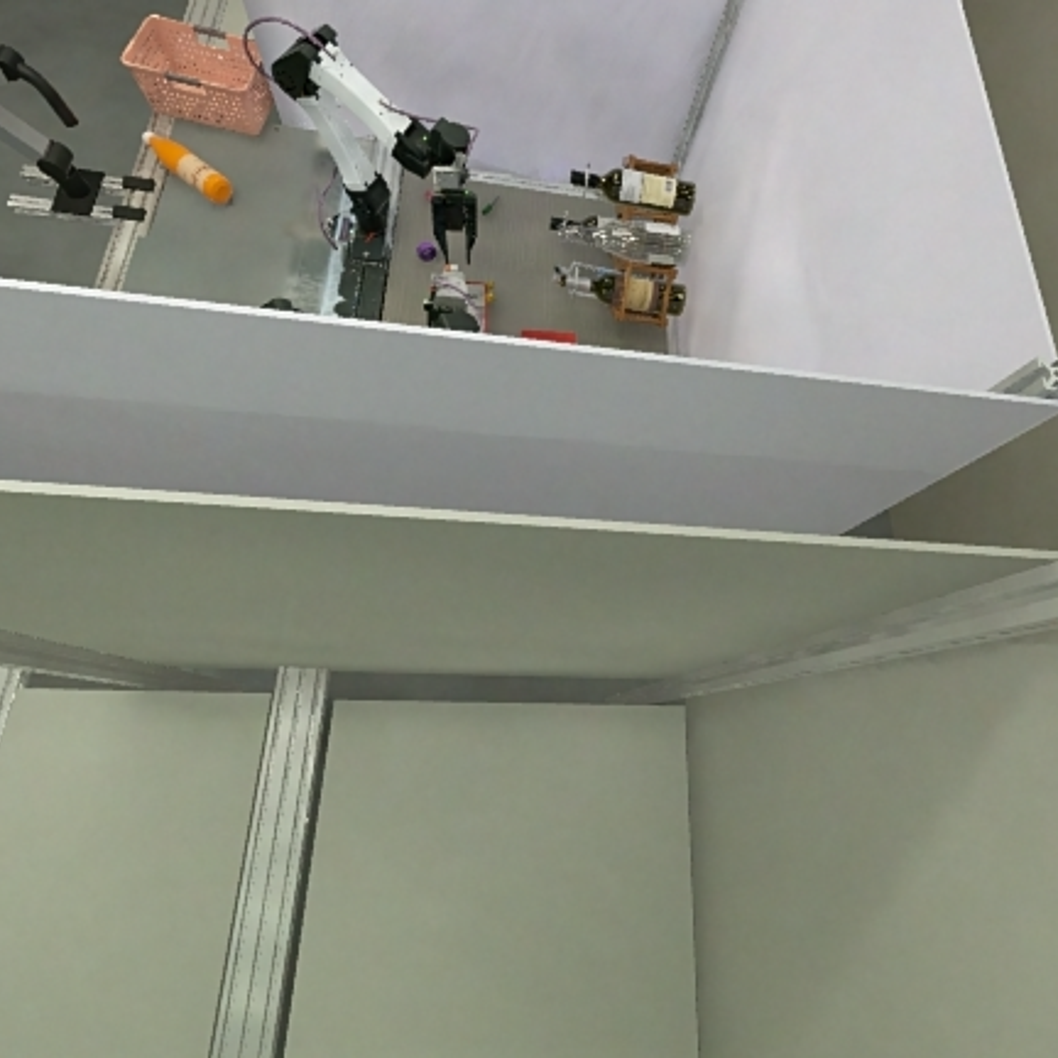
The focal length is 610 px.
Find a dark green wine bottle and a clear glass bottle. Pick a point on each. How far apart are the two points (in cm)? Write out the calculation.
Dark green wine bottle: at (677, 194), depth ≈ 140.6 cm
Clear glass bottle: at (645, 251), depth ≈ 134.6 cm
Gap across the image ≈ 17.7 cm
Depth gap = 140.6 - 134.6 = 6.0 cm
Distance = √(gap across the image² + depth gap²) = √(17.7² + 6.0²) = 18.7 cm
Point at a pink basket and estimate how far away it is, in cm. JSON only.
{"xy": [236, 94], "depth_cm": 143.6}
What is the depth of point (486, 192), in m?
1.623
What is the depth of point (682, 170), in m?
1.670
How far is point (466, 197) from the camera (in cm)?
118.5
